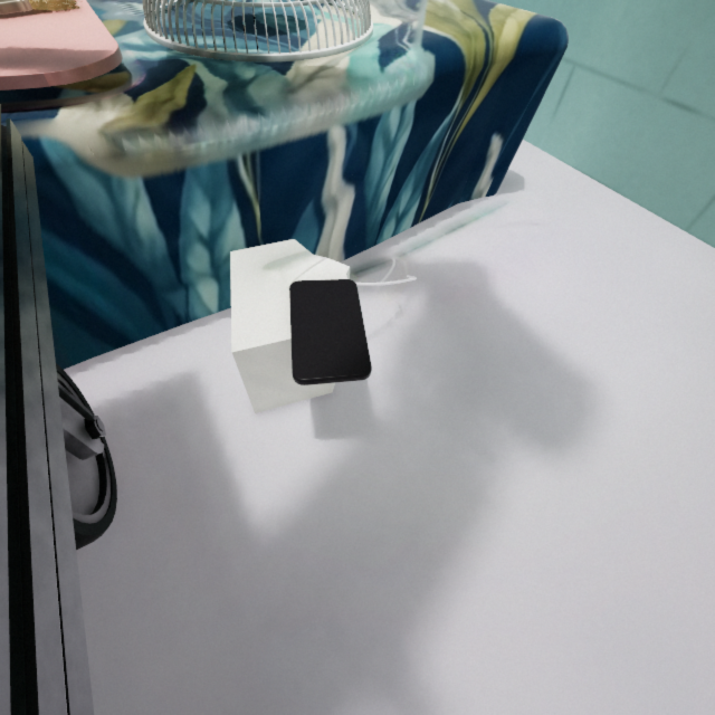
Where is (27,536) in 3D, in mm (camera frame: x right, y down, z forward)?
(-84, 46, 96)

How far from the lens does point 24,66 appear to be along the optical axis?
293mm

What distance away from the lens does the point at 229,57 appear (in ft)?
1.259

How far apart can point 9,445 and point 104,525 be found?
0.820ft

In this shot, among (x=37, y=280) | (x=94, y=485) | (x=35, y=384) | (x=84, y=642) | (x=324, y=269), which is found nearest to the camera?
(x=84, y=642)

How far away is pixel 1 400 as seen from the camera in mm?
107

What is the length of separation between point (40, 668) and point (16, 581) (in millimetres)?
22

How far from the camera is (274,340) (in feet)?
1.173

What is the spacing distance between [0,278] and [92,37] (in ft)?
1.145

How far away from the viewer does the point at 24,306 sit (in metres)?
0.144

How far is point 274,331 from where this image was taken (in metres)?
0.364

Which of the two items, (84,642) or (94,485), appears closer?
(84,642)

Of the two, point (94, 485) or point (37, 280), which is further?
point (94, 485)

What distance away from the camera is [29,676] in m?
0.080

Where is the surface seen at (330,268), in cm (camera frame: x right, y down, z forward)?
(-3.1, -9.9, 42.1)

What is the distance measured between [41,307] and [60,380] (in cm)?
23.3

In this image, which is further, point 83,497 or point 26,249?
point 83,497

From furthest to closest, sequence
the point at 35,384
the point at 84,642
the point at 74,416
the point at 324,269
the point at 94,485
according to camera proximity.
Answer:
the point at 324,269 → the point at 94,485 → the point at 74,416 → the point at 35,384 → the point at 84,642

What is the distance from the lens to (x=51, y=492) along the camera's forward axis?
0.113m

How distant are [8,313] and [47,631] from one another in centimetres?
11.4

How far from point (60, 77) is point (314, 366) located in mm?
300

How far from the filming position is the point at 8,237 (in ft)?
0.555

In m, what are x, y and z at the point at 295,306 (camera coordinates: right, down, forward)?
(-0.061, -0.050, 0.372)
